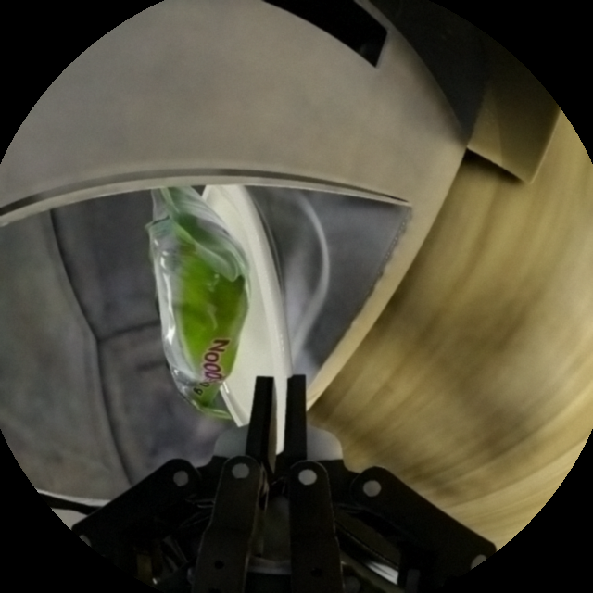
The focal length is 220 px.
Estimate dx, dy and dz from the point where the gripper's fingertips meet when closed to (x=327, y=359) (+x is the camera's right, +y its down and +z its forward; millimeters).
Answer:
(22, -11, 11)

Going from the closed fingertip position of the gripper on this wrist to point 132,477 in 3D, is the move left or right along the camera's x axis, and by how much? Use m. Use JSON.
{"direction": "left", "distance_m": 0.176}

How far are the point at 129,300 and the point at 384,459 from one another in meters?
0.387

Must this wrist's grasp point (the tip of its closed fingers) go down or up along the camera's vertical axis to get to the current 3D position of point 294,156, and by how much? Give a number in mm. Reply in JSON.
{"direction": "up", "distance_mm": 62}

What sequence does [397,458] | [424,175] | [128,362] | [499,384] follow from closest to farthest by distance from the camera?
[424,175] < [499,384] < [397,458] < [128,362]

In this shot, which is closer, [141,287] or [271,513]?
[271,513]

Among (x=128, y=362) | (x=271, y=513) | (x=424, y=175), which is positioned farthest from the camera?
(x=128, y=362)

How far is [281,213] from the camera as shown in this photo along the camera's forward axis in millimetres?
130

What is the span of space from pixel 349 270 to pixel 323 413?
0.184 metres

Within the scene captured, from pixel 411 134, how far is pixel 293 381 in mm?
91

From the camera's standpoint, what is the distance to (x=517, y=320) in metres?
0.070

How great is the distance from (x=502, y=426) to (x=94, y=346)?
0.444 metres

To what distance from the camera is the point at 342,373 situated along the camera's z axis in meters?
0.177

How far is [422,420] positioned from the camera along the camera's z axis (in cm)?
12.2

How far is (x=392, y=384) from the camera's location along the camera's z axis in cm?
13.9

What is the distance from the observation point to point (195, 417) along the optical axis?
240 mm

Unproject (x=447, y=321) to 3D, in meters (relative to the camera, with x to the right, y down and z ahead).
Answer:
(0.082, 0.013, 0.102)

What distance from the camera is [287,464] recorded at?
0.200 ft

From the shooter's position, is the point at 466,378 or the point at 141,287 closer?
the point at 466,378

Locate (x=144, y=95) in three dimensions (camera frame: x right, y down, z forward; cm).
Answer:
(-1.5, -1.9, 1.2)

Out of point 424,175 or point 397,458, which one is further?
point 397,458

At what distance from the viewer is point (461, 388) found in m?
0.098

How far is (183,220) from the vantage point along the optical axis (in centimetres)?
7.8

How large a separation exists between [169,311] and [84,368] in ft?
0.789

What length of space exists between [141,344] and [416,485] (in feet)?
1.315

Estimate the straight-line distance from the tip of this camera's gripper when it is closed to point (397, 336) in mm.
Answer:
80

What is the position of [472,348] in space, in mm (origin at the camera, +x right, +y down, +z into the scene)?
(94, 28, 92)
